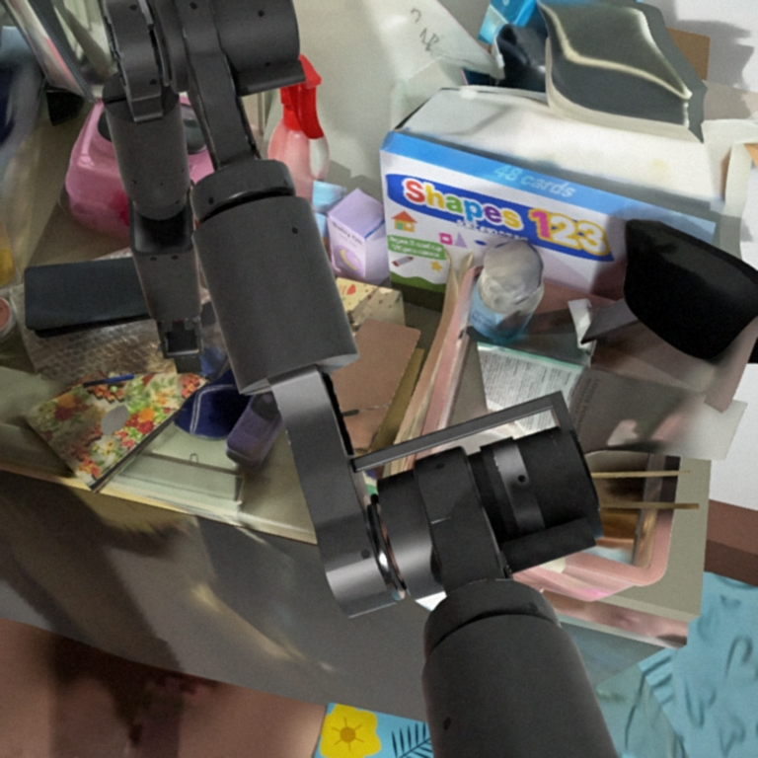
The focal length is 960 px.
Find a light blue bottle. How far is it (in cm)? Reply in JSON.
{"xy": [491, 322], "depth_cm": 83.7}
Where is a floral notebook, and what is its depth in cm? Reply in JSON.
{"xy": [94, 445], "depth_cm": 89.8}
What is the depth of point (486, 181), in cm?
79.3
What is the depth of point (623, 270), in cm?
83.2
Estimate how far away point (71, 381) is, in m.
0.925
